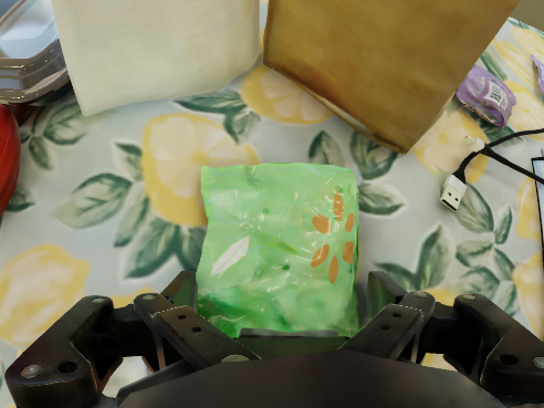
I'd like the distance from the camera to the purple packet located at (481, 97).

I'd say 21.2 centimeters.

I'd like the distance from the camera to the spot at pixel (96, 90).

I'd say 16.5 centimeters.

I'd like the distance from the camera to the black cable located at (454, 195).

I'd say 18.0 centimeters.

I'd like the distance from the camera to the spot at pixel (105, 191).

I'd say 18.2 centimeters.

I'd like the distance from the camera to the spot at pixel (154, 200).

I'd say 17.6 centimeters.

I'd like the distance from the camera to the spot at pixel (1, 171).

I'd say 15.9 centimeters.

